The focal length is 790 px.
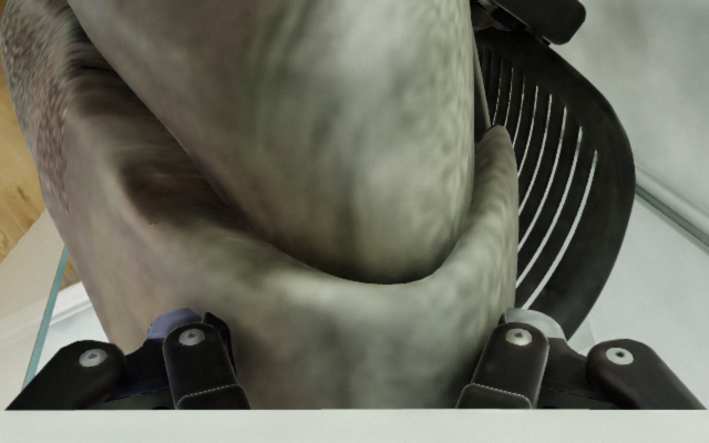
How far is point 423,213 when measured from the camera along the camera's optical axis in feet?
0.50

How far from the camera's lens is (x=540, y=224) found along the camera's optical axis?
33.48 inches

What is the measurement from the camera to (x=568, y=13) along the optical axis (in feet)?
2.81

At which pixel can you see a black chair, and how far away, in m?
[598, 240], 0.780 m

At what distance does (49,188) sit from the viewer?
269mm

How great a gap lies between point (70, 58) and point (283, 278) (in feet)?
0.52

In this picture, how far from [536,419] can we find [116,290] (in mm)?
214

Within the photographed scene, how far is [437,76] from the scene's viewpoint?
0.484 ft

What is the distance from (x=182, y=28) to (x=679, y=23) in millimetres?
826

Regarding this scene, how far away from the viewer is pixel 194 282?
0.17 metres

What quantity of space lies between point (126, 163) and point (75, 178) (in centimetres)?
3.6

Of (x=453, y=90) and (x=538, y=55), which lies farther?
(x=538, y=55)

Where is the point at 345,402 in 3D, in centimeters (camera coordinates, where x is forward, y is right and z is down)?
(15.6, -0.2, 3.6)

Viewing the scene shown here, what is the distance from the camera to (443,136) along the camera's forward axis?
15.0 cm

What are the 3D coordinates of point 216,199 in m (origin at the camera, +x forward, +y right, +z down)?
(0.199, -0.035, -0.005)

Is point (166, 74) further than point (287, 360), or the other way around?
point (166, 74)

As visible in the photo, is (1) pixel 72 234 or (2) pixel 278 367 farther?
(1) pixel 72 234

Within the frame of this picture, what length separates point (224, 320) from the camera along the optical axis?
0.543ft
